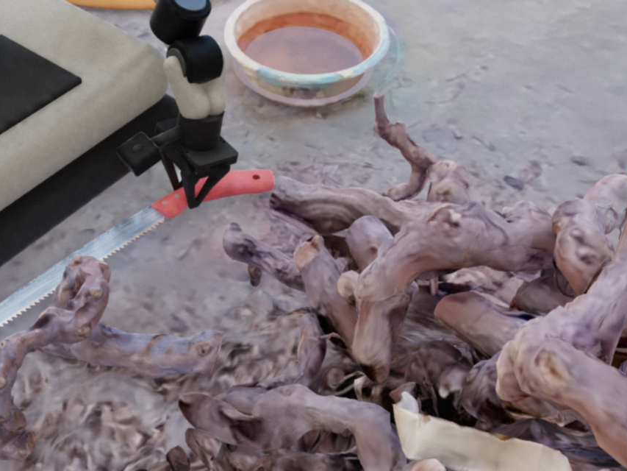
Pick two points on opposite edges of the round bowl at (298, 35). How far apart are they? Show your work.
Actual span ≈ 23.5 cm
Edges: (230, 53), (385, 53)
Span in the image = 385 - 230 = 155 px
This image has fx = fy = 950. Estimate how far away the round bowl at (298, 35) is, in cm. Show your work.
Distance from the camera = focal length * actual span / span in the image = 950 * 23.5 / 155 = 144.0 cm
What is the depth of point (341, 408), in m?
0.801
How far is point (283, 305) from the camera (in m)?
1.169
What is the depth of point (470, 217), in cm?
78.4
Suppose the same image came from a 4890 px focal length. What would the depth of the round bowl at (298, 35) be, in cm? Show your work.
Distance from the camera = focal length * actual span / span in the image = 4890 * 23.5 / 155 = 741.4 cm
